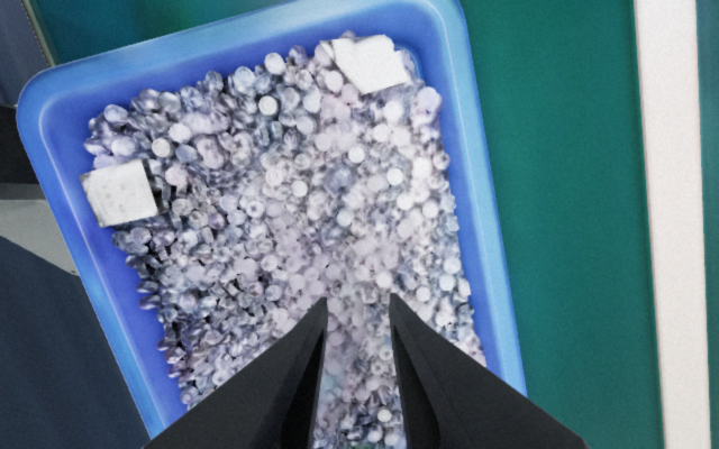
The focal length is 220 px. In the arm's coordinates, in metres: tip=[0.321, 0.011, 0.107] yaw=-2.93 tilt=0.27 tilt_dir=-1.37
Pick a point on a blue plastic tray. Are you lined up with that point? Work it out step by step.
Blue plastic tray: pixel (44, 128)
Where the gripper would land: (357, 268)
Error right in the image: about -0.184 m
Error up in the image: about 0.095 m
Image right, in the arm's axes = (cos(yaw), sin(yaw)) = (cos(-2.93), sin(-2.93)) = (-0.978, -0.210)
Image up, in the arm's axes = (-sin(yaw), cos(yaw)) = (0.210, -0.978)
Move = error right * image right + error up * image up = -0.184 * (-0.978, -0.210) + 0.095 * (0.210, -0.978) = (0.200, -0.054) m
Target = tip + move = (0.321, 0.011) + (0.200, -0.054) = (0.521, -0.043) m
Distance to move = sqrt(0.200^2 + (-0.054)^2) = 0.207 m
Lined up (within 0.02 m)? 0.207 >= 0.02, so no
